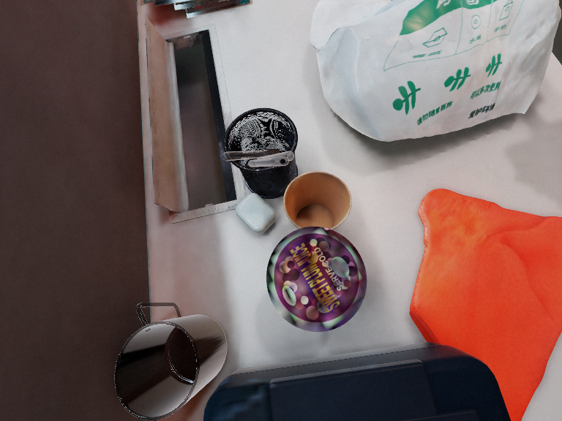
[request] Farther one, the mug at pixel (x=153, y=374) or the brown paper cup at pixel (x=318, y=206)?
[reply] The brown paper cup.
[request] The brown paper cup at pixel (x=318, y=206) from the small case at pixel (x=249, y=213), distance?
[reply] Around 10.1 cm.
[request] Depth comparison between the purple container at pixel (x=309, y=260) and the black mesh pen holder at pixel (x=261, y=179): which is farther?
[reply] The black mesh pen holder.
